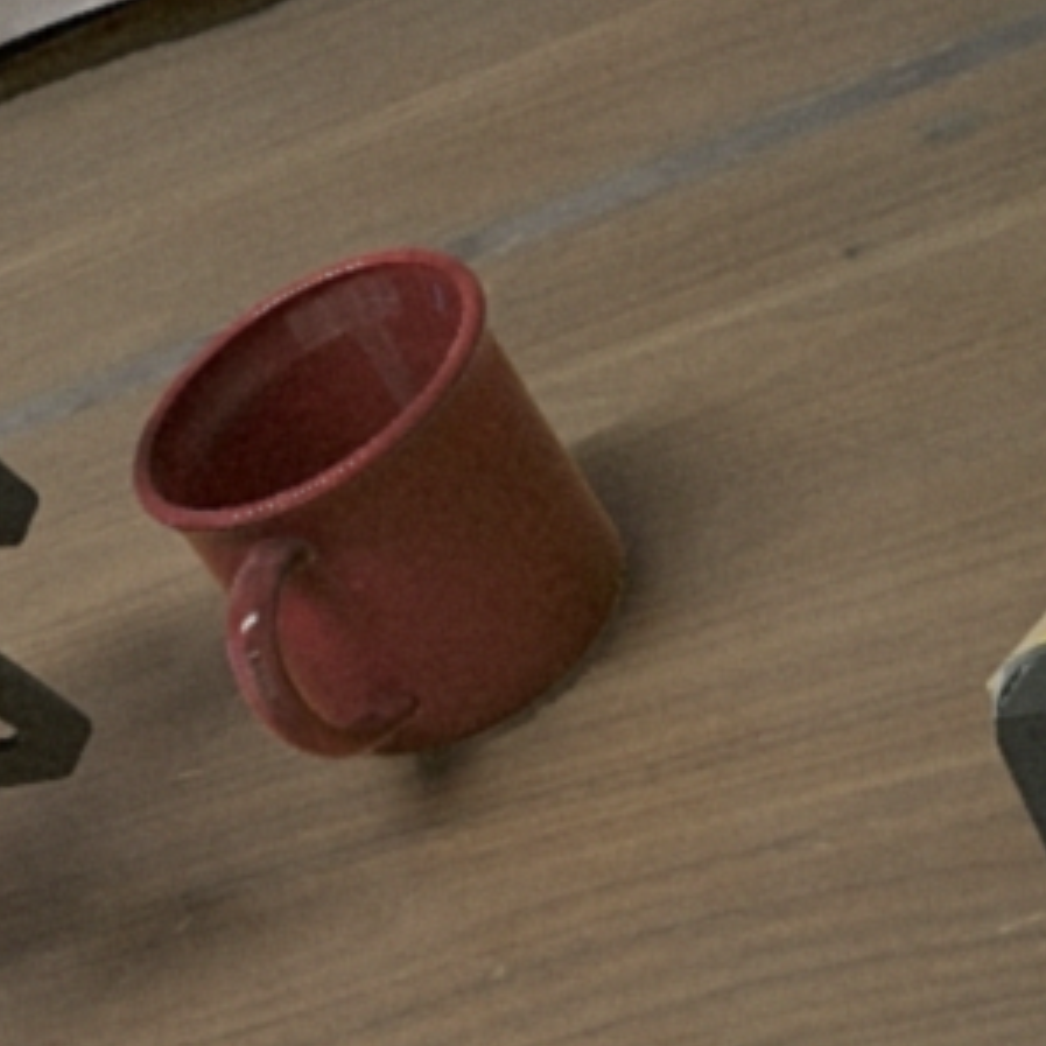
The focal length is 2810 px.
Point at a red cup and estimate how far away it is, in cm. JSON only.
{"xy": [369, 589], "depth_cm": 59.9}
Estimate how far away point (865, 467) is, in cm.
61.9
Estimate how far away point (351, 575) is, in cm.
59.7
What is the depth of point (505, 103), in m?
0.833
